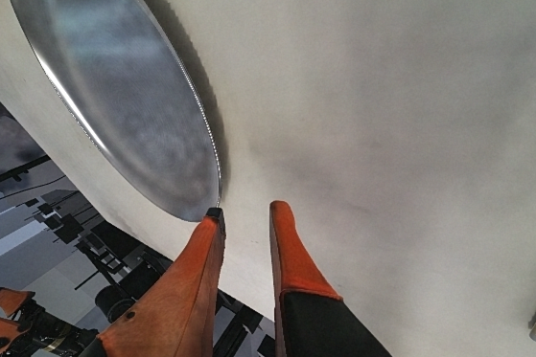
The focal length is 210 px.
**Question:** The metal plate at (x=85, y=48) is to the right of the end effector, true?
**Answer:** no

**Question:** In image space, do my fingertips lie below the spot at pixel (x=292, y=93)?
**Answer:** Yes.

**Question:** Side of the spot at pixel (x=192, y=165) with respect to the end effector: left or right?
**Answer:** The side of the gripper that the spot at pixel (x=192, y=165) is on is the left.

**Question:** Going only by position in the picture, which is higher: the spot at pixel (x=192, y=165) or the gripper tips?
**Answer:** In the picture, the spot at pixel (x=192, y=165) appears higher than the gripper tips.

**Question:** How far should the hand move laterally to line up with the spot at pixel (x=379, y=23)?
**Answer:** The lateral shift required before the jaws line up with the spot at pixel (x=379, y=23) is 1.9 in right.

